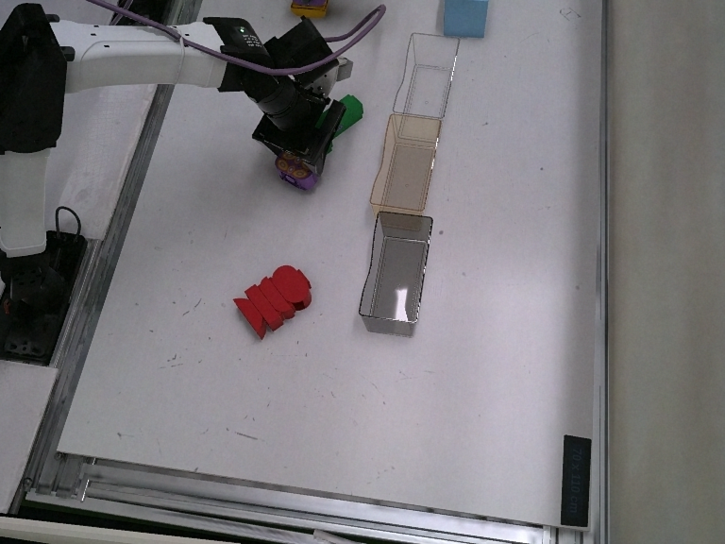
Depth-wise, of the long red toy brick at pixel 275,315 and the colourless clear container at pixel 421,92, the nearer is the long red toy brick.
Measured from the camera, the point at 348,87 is 114.1 cm away.
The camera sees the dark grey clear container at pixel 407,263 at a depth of 99.3 cm.
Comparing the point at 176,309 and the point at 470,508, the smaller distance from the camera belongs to the point at 470,508.
